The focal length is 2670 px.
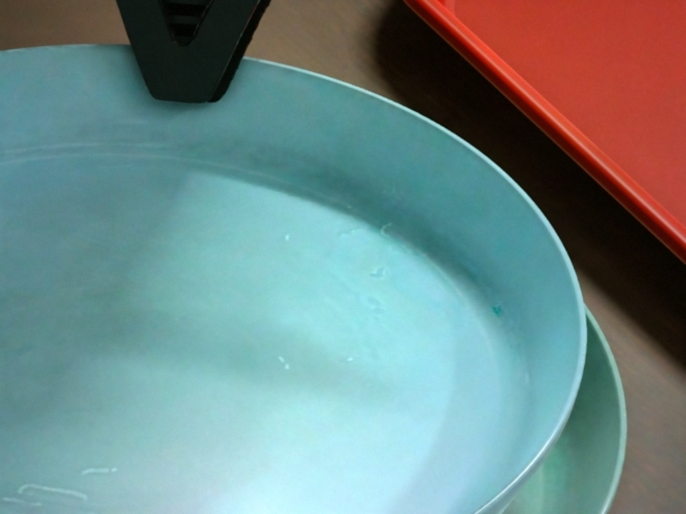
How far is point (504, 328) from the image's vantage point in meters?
0.55

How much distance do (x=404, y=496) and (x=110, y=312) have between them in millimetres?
80

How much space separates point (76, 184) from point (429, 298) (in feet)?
0.28

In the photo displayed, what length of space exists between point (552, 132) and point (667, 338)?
62mm

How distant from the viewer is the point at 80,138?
0.59m

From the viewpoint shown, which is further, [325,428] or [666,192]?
[666,192]

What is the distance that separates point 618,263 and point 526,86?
0.05m

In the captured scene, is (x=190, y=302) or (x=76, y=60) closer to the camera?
(x=190, y=302)

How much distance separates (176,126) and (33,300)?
0.07 m

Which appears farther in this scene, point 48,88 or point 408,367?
point 48,88

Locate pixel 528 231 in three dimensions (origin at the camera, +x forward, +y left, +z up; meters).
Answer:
(0.552, -0.038, 0.005)

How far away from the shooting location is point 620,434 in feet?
1.73

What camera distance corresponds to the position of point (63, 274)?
1.827 ft

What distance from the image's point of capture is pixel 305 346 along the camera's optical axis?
542mm

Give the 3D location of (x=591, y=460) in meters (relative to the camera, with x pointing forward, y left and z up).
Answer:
(0.539, -0.050, -0.041)

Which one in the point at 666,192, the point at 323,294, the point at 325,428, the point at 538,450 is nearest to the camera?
the point at 538,450

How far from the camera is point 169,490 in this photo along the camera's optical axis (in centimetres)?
50.4

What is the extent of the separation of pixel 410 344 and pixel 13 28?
0.626 feet

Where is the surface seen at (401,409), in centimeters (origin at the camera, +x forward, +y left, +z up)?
(52.7, -1.2, -3.0)

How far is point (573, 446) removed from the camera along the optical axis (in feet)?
1.80

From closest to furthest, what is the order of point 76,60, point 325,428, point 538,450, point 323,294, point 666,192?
point 538,450, point 325,428, point 323,294, point 76,60, point 666,192

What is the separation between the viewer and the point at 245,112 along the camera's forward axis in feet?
1.95

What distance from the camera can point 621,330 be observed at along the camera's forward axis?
1.948 ft
